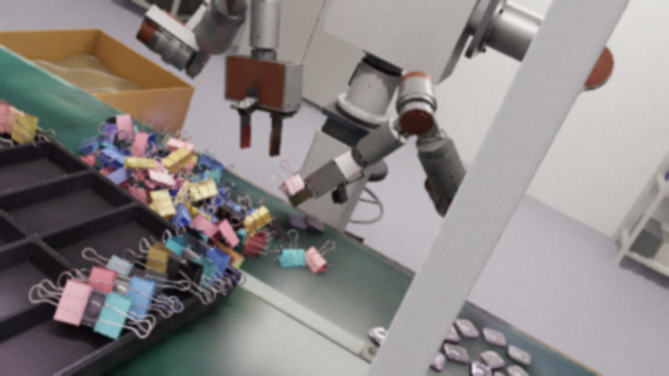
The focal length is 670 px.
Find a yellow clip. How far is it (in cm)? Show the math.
Position in the image: (130, 165)
Edges: (124, 162), (152, 160)
Apparent size = √((152 − 124)² + (162 − 160)²) = 28 px
Real size ≈ 5.1 cm
Distance = focal length × real size / apparent size = 670 × 5.1 / 28 = 122.0 cm
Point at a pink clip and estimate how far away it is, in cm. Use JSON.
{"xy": [230, 234], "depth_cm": 122.6}
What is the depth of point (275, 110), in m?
1.173
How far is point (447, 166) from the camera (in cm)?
125.3
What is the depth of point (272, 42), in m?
1.169
